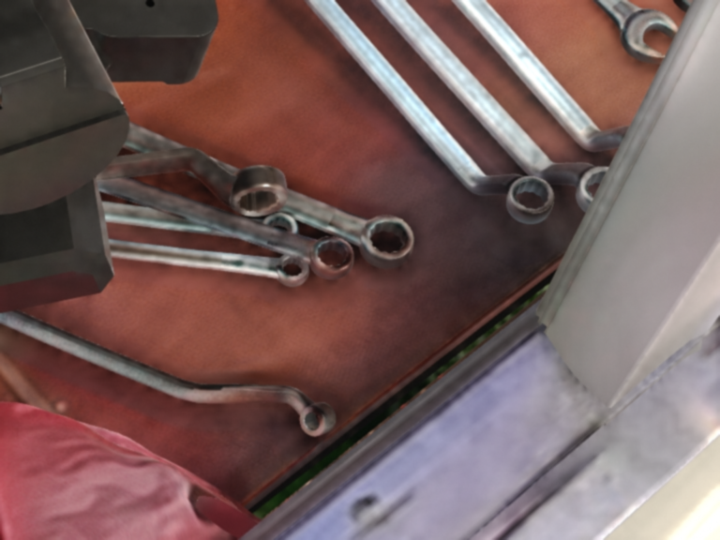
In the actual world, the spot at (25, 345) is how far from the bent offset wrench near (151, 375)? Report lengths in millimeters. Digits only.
54
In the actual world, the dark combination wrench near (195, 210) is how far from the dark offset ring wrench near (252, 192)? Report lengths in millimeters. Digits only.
26
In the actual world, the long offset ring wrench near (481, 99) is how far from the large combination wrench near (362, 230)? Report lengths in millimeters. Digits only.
89
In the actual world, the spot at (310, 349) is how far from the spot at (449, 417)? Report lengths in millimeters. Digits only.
106
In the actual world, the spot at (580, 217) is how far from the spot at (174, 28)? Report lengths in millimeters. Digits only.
237
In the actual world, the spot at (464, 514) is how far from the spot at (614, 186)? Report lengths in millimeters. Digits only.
130
